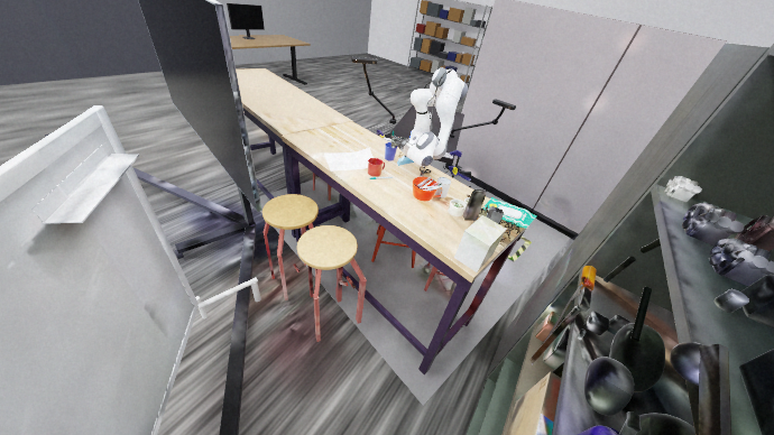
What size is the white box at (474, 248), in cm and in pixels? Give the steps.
Actual size ≈ 21.4 cm
Endpoints: (465, 265), (491, 221)
Apparent size = √((491 - 465)² + (265 - 221)²) = 51 px
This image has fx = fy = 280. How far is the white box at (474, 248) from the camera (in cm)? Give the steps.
Distance from the camera = focal length × actual size / apparent size = 280 × 21.4 / 51 = 117.5 cm
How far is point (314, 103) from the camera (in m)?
2.387
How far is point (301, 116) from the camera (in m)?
2.140
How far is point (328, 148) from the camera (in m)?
1.801
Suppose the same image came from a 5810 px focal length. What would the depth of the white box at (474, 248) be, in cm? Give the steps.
Distance from the camera = focal length × actual size / apparent size = 5810 × 21.4 / 51 = 2437.9 cm
